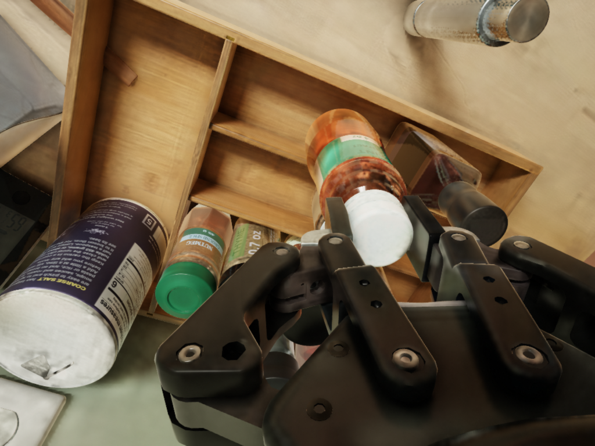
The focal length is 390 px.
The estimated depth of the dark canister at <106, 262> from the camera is 28 cm.
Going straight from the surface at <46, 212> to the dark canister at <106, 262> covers 12 cm.
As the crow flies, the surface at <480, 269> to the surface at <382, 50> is 26 cm.
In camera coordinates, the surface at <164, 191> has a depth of 36 cm.
